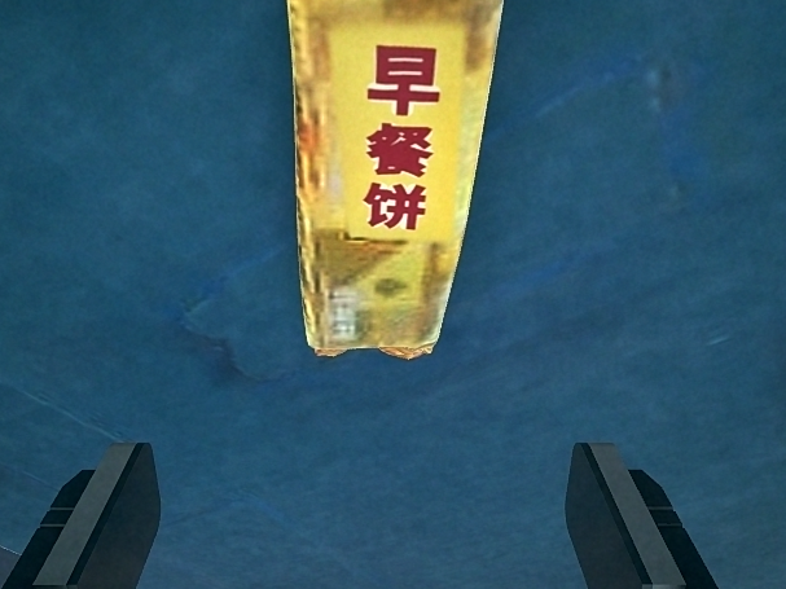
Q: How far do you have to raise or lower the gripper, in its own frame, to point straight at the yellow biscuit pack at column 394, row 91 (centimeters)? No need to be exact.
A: up: 6 cm
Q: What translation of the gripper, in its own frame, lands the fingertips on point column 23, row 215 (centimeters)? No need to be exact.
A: left: 14 cm, up: 0 cm, forward: 15 cm
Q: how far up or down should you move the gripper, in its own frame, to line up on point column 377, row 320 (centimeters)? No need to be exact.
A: down: 3 cm
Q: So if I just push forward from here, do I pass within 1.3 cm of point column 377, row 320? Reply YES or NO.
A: NO
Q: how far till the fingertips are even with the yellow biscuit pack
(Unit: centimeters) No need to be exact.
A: 8 cm
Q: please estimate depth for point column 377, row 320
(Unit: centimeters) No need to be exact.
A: 27 cm
